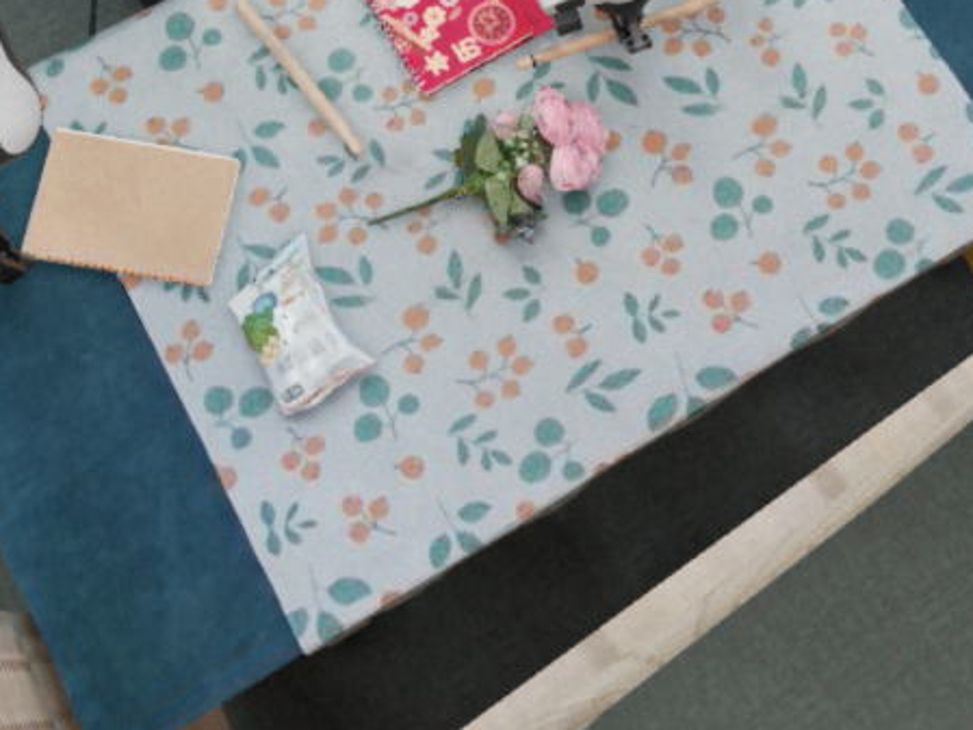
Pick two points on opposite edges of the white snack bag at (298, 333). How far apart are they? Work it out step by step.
True size ~ 15.6 cm
Edges: (260, 268), (331, 389)
Size in the image = sqrt((331 - 260)**2 + (389 - 268)**2) = 140 px
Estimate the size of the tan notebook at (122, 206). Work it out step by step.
True size ~ 21.2 cm
Edges: (37, 191), (225, 224)
Size in the image = sqrt((225 - 37)**2 + (224 - 191)**2) = 191 px
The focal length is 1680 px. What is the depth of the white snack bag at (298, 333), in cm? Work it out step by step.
Depth = focal length * true size / size in the image = 1680 * 15.6 / 140 = 187.2 cm
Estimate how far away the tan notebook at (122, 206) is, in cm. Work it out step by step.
Depth = focal length * true size / size in the image = 1680 * 21.2 / 191 = 186.5 cm
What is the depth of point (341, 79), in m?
1.896
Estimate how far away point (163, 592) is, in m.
1.733
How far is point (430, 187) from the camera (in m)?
1.859
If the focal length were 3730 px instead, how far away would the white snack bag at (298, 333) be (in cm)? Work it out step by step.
Depth = focal length * true size / size in the image = 3730 * 15.6 / 140 = 415.6 cm
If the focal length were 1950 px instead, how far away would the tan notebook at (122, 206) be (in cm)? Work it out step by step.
Depth = focal length * true size / size in the image = 1950 * 21.2 / 191 = 216.4 cm
